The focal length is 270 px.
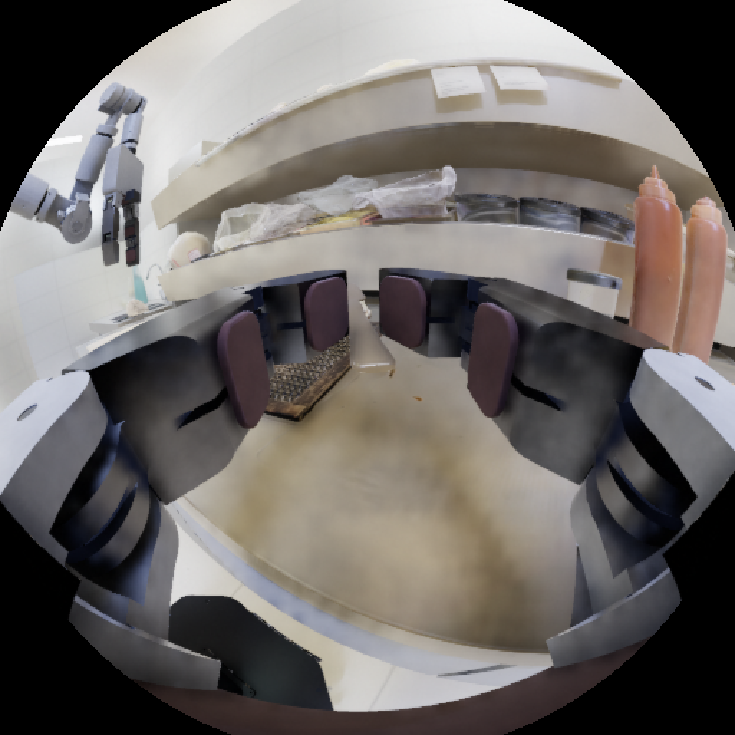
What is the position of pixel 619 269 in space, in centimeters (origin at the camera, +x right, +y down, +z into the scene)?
(38.8, -15.2, 26.7)

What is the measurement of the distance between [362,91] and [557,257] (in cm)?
44.7

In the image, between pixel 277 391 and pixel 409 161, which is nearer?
pixel 277 391

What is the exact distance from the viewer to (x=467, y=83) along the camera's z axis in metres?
0.23

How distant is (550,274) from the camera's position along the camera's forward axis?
33.6cm

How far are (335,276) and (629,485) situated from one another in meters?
0.12

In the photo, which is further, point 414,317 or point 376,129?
point 376,129

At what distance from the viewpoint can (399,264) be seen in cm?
44.3

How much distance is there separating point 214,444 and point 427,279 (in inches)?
3.54

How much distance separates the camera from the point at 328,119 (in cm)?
36.3

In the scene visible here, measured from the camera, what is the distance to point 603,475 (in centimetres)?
3.3

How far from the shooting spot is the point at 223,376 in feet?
0.19

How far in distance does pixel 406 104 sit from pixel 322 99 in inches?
6.83

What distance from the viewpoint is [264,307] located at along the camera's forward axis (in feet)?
0.32

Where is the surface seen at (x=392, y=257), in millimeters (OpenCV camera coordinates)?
(43, -190, 439)

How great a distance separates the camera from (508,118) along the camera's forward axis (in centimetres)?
25.5

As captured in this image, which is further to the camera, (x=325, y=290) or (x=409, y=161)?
(x=409, y=161)

